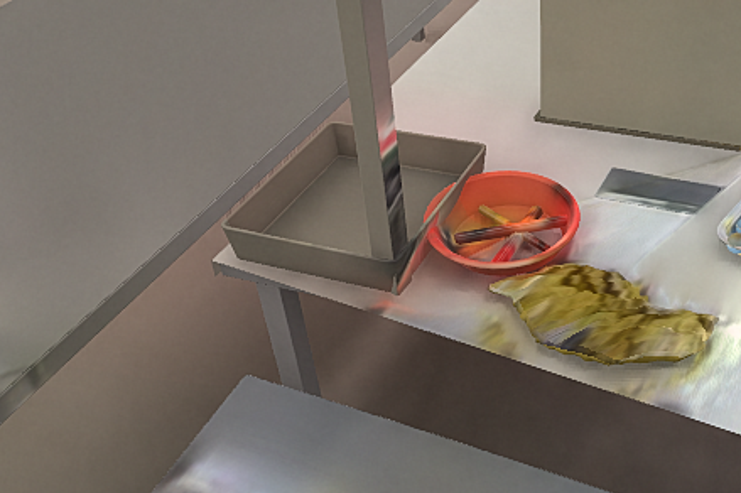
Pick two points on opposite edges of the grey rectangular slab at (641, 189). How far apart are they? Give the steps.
Physical size ≈ 13.3 cm
Edge pixels: (602, 182), (707, 201)
Size in the image = √((707 − 602)² + (201 − 182)²) = 107 px
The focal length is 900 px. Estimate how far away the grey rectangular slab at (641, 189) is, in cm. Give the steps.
Depth = focal length × physical size / size in the image = 900 × 13.3 / 107 = 111.9 cm
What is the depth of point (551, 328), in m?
0.934
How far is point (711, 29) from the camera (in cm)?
112.0
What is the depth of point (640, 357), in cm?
88.6
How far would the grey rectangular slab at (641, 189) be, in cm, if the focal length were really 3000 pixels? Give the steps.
Depth = focal length × physical size / size in the image = 3000 × 13.3 / 107 = 372.9 cm
